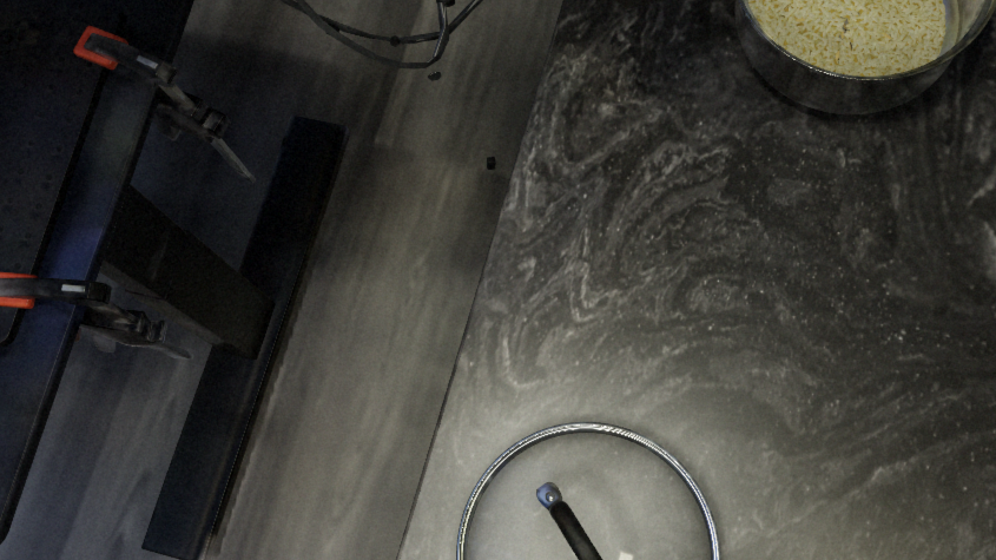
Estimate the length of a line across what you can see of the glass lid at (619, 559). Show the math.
Actual span ≈ 16.7 cm
Opposite edges: (456, 559), (719, 559)
Span in pixels = 719 - 456 = 263 px
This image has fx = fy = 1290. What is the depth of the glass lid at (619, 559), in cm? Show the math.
Distance from the camera = focal length * actual span / span in pixels = 1290 * 16.7 / 263 = 81.9 cm
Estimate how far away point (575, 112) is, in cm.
94.1
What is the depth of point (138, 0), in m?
1.113
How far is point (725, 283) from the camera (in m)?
0.887
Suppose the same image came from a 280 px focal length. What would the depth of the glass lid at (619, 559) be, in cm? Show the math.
Distance from the camera = focal length * actual span / span in pixels = 280 * 16.7 / 263 = 17.8 cm
